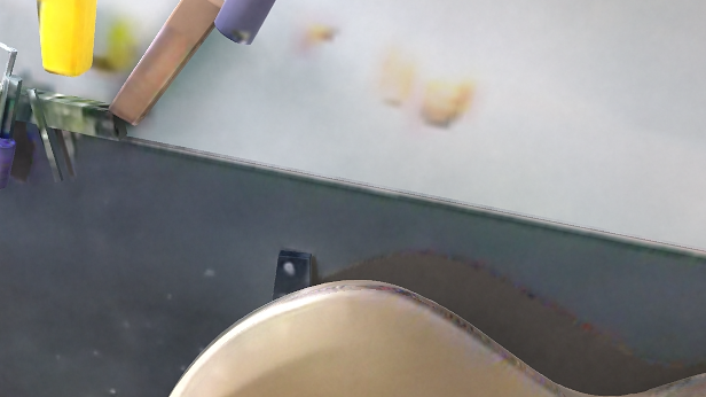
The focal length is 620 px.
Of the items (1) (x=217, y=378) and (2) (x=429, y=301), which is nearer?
(1) (x=217, y=378)

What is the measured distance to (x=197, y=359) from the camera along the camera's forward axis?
0.35 m

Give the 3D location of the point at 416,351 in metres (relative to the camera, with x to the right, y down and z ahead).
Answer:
(0.036, 0.086, 0.352)

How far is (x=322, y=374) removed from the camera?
13.59 inches

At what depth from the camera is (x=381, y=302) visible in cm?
35.1

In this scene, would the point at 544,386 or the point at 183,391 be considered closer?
the point at 183,391

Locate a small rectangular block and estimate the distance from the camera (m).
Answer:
(194, 8), 0.342 m

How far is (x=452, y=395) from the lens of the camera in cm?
35.4

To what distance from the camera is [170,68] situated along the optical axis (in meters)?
0.36

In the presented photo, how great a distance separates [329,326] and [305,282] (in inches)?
3.15

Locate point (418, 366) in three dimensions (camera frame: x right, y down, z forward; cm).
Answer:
(3.7, 9.5, 35.2)

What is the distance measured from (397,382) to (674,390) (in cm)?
18.0

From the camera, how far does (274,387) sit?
342 mm

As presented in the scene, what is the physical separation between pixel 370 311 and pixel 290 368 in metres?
0.06

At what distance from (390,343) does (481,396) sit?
0.06m

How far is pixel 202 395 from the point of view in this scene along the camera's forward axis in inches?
13.27

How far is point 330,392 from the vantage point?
1.132 ft
